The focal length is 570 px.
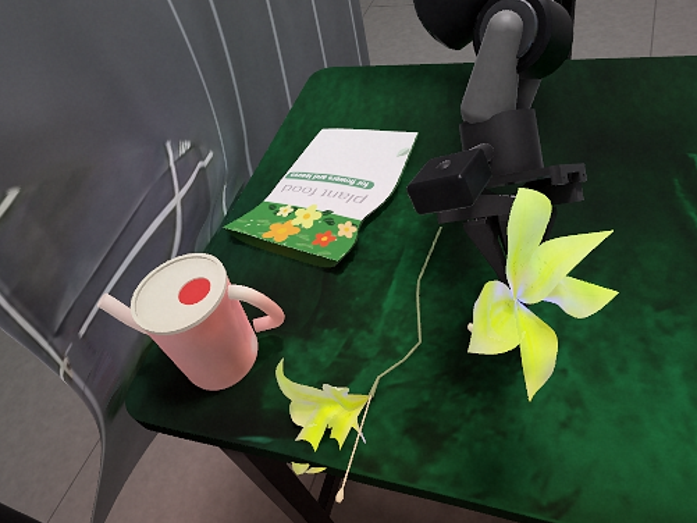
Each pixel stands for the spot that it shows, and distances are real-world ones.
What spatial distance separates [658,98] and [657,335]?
0.373m

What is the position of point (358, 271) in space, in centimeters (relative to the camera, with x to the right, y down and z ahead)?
(1.1, 1.2, 67.8)

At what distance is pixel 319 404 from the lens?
1.809 ft

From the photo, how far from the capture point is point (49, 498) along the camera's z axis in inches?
55.44

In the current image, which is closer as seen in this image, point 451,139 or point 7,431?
point 451,139

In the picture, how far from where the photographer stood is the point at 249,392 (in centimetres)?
60.4

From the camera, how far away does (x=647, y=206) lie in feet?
2.114

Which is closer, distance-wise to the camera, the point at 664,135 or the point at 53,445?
the point at 664,135

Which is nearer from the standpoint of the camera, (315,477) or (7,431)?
(315,477)

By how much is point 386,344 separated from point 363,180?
9.61 inches

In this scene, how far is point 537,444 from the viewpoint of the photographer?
0.504m

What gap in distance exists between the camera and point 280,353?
2.057 feet

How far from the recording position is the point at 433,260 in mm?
663

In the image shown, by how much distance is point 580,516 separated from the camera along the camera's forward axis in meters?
0.461

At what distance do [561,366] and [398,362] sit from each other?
0.513 ft

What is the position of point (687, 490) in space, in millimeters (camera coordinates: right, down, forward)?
(270, 182, 456)

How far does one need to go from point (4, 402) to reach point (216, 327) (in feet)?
4.683
